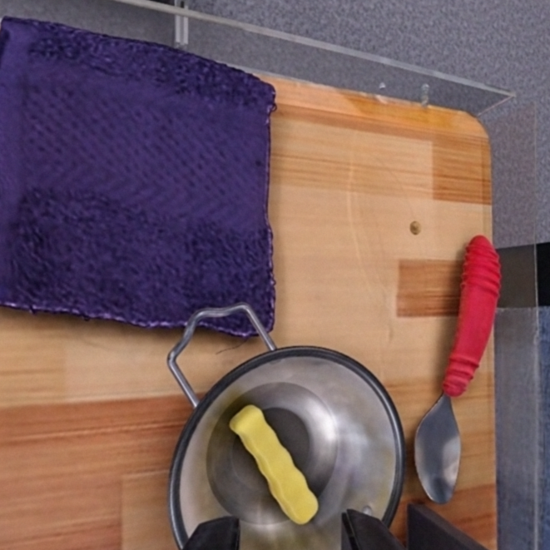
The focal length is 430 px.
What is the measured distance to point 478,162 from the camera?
0.783 feet

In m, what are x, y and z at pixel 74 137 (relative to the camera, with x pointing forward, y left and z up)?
(0.150, 0.070, 0.048)

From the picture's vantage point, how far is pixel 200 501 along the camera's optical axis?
6.47 inches

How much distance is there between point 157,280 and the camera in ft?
0.528

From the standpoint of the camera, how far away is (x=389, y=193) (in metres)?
0.216

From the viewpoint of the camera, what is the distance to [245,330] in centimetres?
17.4

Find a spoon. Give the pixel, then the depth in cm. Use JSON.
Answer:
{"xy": [479, 304], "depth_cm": 21.3}

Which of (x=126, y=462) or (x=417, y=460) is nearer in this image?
(x=126, y=462)

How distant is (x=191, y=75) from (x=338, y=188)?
82 millimetres

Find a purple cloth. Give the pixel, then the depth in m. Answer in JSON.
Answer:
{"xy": [182, 227], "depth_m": 0.166}

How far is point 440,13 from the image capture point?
1.019 meters

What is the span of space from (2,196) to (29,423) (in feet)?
0.268

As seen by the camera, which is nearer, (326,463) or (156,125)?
(156,125)

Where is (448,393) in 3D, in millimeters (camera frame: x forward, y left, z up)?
(214, -87, -60)

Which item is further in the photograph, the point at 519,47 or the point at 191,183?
the point at 519,47

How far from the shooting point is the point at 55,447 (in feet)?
0.512

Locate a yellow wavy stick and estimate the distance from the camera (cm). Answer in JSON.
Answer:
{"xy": [278, 477], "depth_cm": 17.0}

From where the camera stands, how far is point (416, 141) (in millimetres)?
224

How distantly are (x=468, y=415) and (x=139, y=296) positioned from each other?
0.183m

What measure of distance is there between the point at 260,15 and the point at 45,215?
863 millimetres
